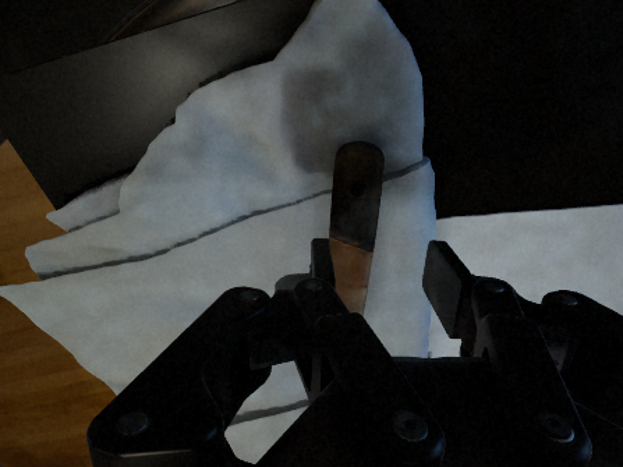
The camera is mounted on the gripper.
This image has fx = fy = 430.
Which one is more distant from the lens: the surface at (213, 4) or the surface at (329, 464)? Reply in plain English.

The surface at (213, 4) sits farther back.

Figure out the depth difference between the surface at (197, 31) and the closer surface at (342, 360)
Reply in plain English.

96 mm farther.

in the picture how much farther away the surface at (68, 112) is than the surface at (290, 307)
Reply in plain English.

76 mm, approximately.

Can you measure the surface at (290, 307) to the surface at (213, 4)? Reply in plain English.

878 mm or so.

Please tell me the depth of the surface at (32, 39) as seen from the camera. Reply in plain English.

That's 458 mm.

